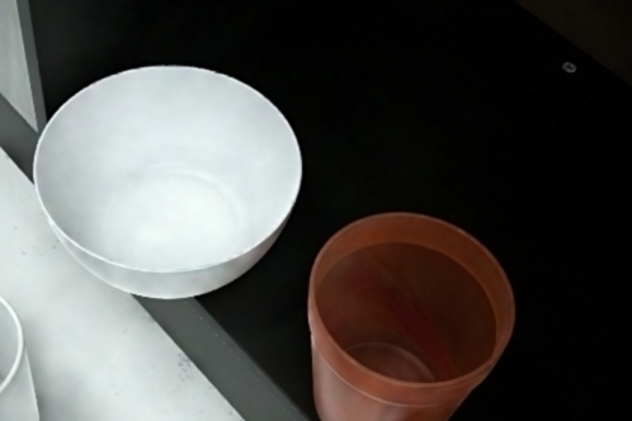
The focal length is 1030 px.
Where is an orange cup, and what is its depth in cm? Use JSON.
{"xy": [399, 354], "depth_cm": 45.0}
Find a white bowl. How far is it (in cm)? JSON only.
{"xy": [179, 225], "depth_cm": 48.4}
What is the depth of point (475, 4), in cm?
59.4
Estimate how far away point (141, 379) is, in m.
0.53
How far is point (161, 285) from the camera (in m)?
0.42
